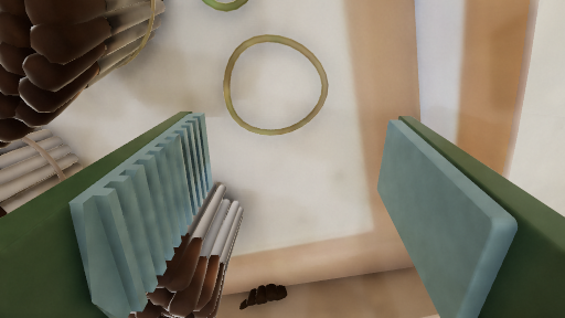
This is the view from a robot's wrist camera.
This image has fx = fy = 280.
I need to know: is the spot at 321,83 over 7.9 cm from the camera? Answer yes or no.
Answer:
Yes
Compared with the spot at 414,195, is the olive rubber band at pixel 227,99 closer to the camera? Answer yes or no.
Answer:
No
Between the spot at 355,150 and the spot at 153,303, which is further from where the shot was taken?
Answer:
The spot at 355,150
